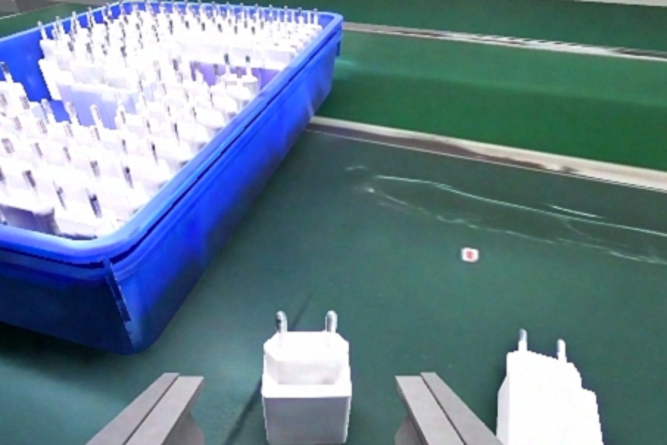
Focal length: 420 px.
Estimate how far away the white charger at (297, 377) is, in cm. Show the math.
Real span ≈ 3.7 cm
Edge pixels: (262, 377), (350, 377)
Span in the image = 350 − 262 = 88 px
Distance = focal length × real span / span in the image = 420 × 3.7 / 88 = 17.7 cm
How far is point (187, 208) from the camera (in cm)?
23.6
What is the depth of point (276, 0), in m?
1.039
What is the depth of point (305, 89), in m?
0.431
